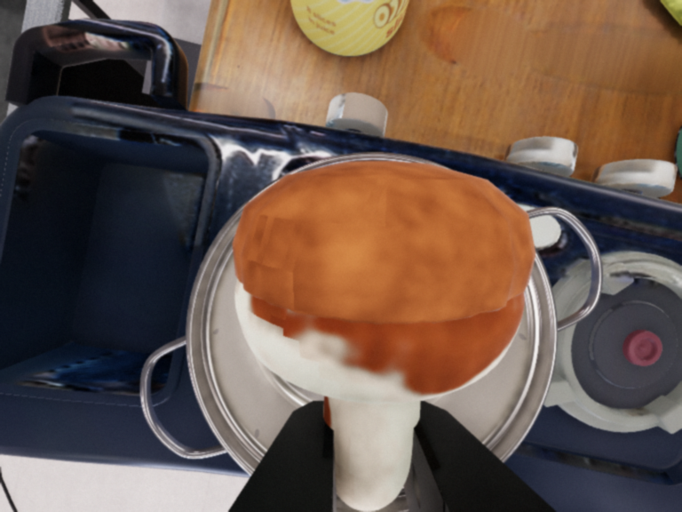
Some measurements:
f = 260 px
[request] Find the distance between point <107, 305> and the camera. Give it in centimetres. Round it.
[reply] The camera is 14 centimetres from point <107, 305>.
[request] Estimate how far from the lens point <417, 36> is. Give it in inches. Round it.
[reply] Around 6 inches.
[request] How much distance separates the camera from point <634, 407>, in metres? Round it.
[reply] Point <634, 407> sits about 0.11 metres away.
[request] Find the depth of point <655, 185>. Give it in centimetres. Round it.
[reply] Depth: 12 centimetres.
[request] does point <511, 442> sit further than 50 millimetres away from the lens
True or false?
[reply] True.
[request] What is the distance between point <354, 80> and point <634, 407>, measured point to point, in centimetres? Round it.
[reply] About 21 centimetres, straight-line.
